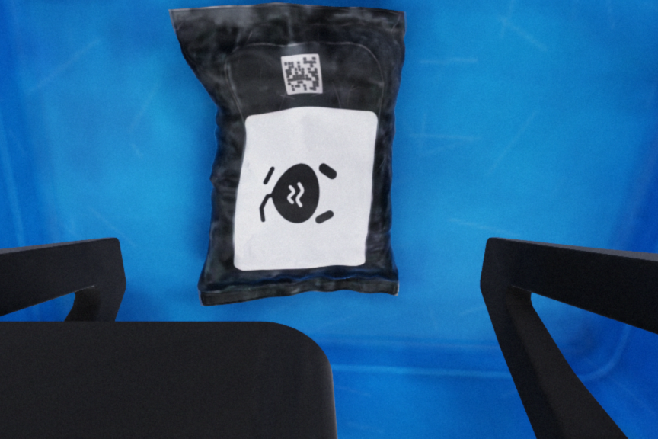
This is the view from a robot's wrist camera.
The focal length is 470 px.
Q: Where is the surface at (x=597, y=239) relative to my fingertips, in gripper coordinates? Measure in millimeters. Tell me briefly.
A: You'd move 136 mm right, 37 mm down and 91 mm forward.
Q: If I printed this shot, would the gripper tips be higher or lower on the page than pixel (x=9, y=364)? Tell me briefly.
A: The gripper tips are higher in the shot.
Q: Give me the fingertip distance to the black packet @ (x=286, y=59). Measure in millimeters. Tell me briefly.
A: The gap is 79 mm.
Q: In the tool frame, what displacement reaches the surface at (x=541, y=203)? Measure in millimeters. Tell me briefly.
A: Go 107 mm right, 19 mm down and 91 mm forward.
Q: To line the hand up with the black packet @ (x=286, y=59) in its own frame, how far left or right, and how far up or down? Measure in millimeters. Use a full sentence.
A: It's 6 mm left and 45 mm up in the gripper's frame.
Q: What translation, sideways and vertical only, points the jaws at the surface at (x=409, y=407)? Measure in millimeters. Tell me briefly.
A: 47 mm right and 103 mm down, then it's aligned.
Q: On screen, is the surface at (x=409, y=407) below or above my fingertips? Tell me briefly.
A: The surface at (x=409, y=407) appears below the fingertips in the image.
